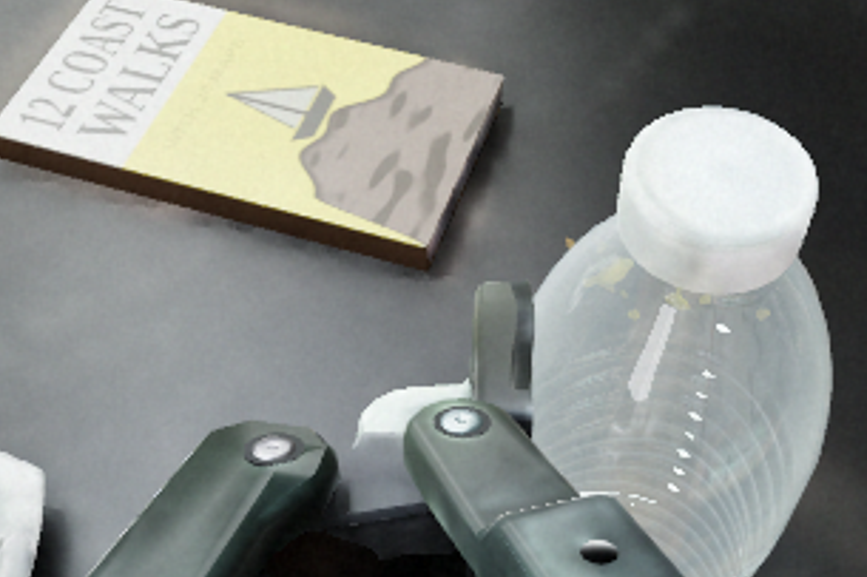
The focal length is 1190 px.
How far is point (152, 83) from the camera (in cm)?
45.8
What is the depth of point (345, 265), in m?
0.427
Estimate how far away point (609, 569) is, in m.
0.091
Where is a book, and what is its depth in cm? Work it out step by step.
Location: (268, 120)
Opposite edges: (43, 62), (471, 176)
Size in pixels = √((471 − 43)² + (176 − 62)²) = 443 px
True size ≈ 17.6 cm
Distance from the camera = focal length × true size ÷ size in pixels = 1190 × 17.6 ÷ 443 = 47.3 cm
